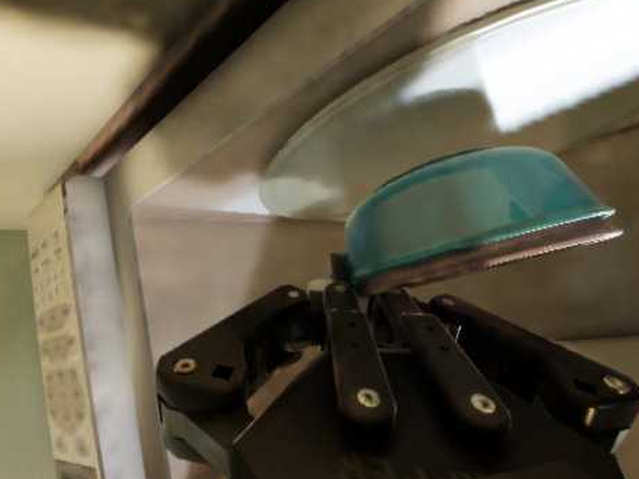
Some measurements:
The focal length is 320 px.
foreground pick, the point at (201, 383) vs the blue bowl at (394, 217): The point at (201, 383).
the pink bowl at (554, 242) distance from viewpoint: 10.5 centimetres.
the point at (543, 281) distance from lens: 38.9 centimetres.
